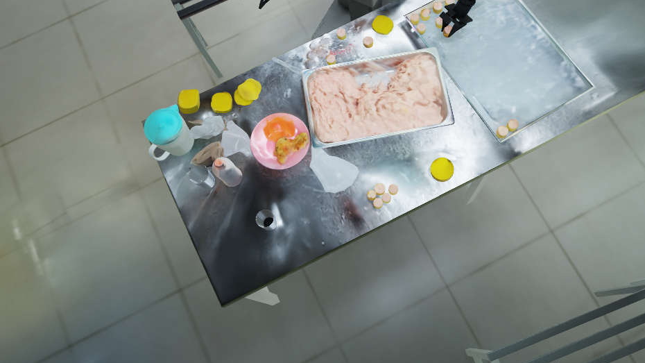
* **the jug turquoise lid width estimate:** 0.5 ft
